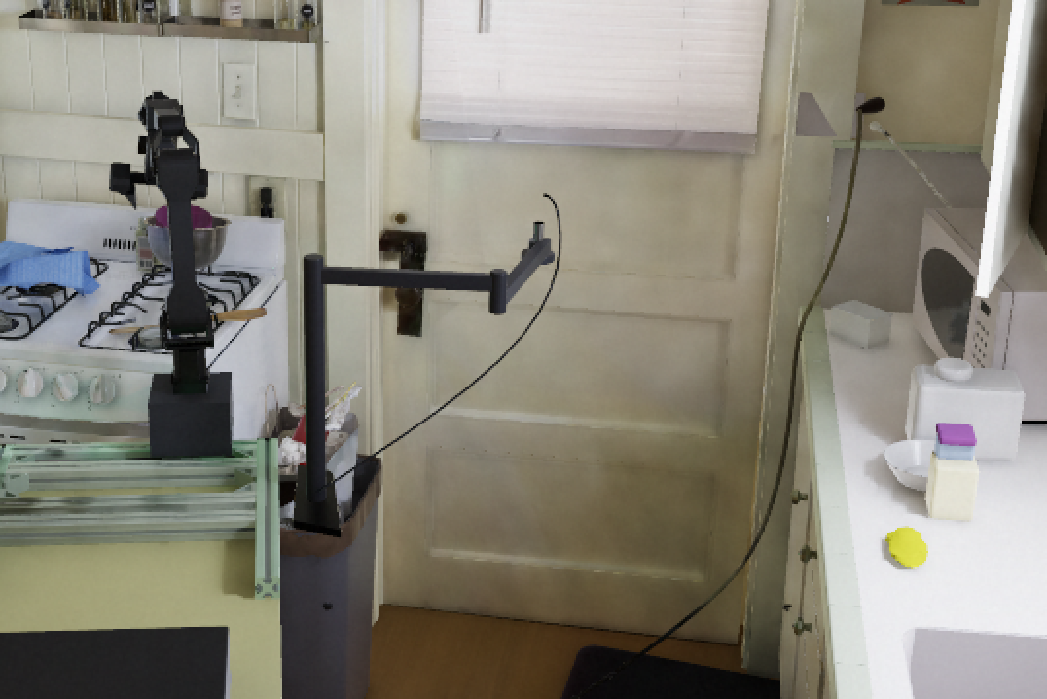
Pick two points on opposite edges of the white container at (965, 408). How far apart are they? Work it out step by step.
Actual size: about 17.6 cm
Edges: (909, 400), (1021, 416)
Size in pixels = sqrt((1021 - 909)^2 + (416 - 400)^2) = 113 px
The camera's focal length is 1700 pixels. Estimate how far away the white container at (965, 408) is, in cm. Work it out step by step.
Distance from the camera = focal length * actual size / size in pixels = 1700 * 17.6 / 113 = 264.8 cm
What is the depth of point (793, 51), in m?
3.330
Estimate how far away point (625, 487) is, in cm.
385.7
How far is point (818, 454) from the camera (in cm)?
280.5
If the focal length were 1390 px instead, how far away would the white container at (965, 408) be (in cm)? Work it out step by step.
Distance from the camera = focal length * actual size / size in pixels = 1390 * 17.6 / 113 = 216.5 cm
